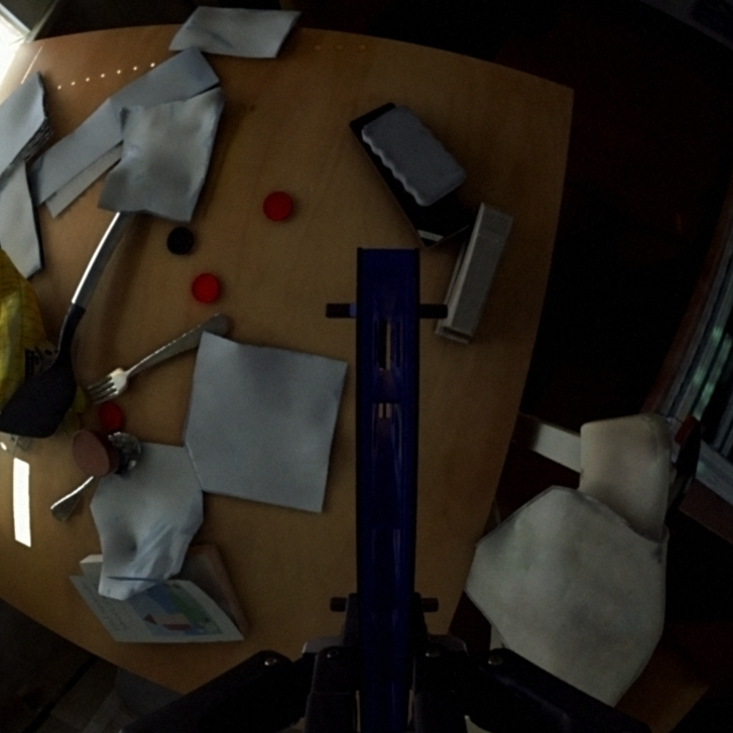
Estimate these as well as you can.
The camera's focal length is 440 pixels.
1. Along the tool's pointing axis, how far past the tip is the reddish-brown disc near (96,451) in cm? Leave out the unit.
25.7
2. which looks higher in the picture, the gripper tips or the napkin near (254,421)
the napkin near (254,421)
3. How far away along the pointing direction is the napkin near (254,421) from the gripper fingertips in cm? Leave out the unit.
28.6
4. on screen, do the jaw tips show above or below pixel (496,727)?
above
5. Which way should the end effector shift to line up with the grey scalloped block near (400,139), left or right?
right
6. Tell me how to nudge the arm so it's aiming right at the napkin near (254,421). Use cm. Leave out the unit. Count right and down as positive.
-13.4, -2.8
